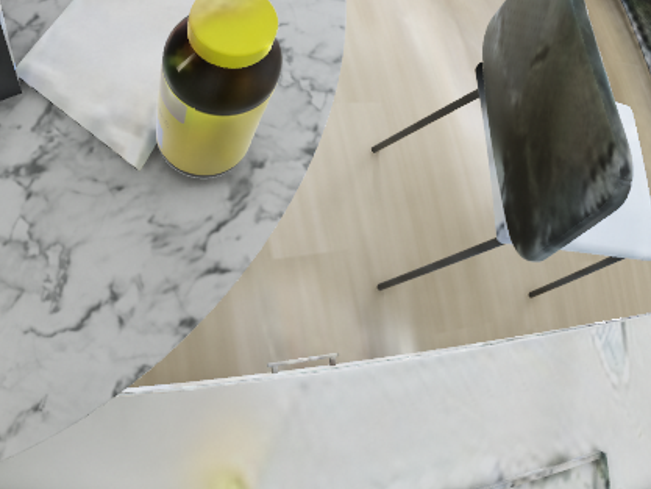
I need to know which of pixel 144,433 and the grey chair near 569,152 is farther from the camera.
The grey chair near 569,152 sits farther back.

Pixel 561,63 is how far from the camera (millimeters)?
I'd estimate 644 mm.

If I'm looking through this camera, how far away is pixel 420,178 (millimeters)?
I'd say 1391 mm.

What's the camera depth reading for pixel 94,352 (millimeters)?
About 374 mm.

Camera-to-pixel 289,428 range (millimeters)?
I'd estimate 539 mm.

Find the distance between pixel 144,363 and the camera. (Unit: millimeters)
Looks like 384 mm.

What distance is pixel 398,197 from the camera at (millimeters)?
Maybe 1357 mm.

